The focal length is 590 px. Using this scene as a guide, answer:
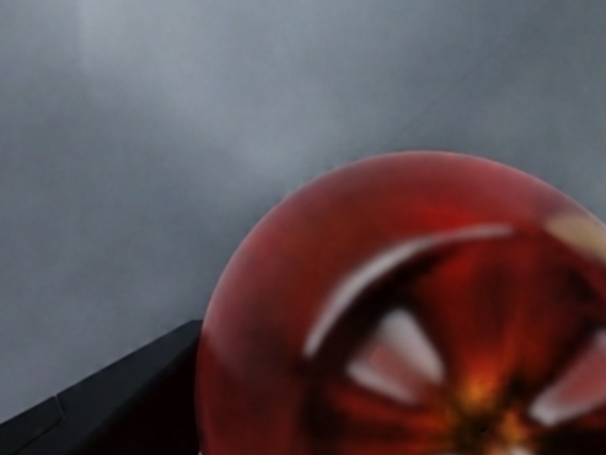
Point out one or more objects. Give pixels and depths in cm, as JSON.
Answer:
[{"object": "red apple", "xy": [491, 337], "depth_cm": 5.9}]

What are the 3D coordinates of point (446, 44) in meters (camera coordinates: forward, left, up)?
(0.149, -0.038, 0.049)

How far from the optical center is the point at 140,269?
0.489ft

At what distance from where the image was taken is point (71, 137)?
0.503 feet

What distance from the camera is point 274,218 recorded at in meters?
0.090

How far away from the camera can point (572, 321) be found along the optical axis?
2.44 inches

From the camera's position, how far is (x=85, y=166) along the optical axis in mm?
152

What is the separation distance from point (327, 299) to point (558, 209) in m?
0.029

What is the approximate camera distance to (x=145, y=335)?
148 millimetres

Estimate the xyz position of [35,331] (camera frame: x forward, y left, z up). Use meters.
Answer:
(0.149, 0.063, -0.023)

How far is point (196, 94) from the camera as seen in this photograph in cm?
15.2

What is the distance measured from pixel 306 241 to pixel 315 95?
8.5 cm

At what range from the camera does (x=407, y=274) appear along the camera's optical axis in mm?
64
